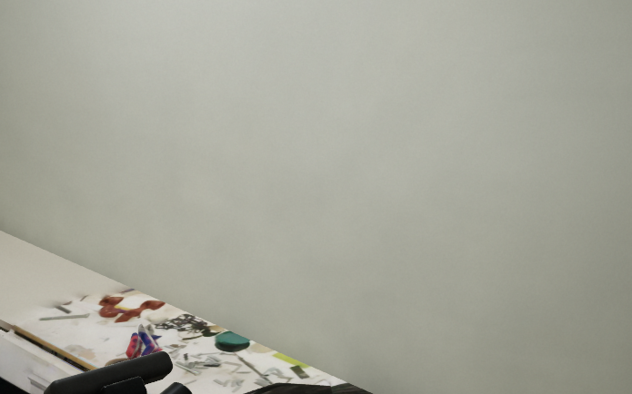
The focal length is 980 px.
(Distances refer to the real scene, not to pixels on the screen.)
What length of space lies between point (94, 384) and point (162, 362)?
106 mm

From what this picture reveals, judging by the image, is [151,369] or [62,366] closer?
[151,369]

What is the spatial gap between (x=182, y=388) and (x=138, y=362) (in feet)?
1.559

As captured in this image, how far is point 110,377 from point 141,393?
0.150 ft

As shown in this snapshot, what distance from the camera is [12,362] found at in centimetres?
246.7

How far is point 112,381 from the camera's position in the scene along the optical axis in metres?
1.282

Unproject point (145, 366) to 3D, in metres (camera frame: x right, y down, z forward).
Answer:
(-0.228, 0.228, 1.320)

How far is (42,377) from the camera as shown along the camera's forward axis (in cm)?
239.4

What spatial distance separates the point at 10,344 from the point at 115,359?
30.6 centimetres

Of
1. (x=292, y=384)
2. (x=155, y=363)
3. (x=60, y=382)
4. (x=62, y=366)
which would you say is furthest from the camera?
(x=62, y=366)

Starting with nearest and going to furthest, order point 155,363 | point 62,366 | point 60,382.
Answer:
point 60,382 → point 155,363 → point 62,366

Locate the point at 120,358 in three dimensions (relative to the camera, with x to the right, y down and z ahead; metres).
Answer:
(-0.467, 0.386, 2.353)

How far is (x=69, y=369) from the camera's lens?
233.0 centimetres

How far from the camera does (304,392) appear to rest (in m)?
2.151

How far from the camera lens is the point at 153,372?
4.343 ft

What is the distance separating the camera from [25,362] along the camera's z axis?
2.428 m

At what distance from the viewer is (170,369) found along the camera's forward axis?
1.343 m

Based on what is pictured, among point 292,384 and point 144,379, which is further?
point 292,384

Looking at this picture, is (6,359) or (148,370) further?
(6,359)

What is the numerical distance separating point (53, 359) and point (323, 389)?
0.679 meters

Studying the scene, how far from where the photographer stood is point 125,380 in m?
1.286

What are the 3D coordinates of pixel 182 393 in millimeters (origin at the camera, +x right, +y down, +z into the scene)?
(-240, 354, 1769)

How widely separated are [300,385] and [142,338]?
478mm
